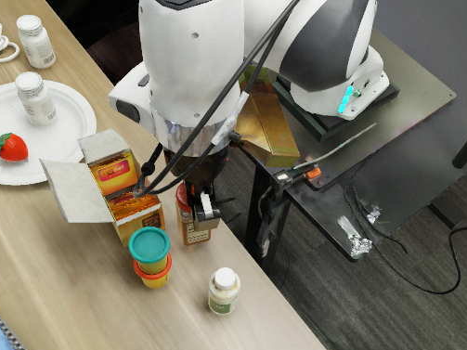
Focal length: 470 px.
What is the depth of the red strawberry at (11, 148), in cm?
71.3
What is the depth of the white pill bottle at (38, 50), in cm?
85.7
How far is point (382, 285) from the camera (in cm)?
191.1
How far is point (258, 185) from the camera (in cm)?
116.6
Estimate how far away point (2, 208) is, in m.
0.721
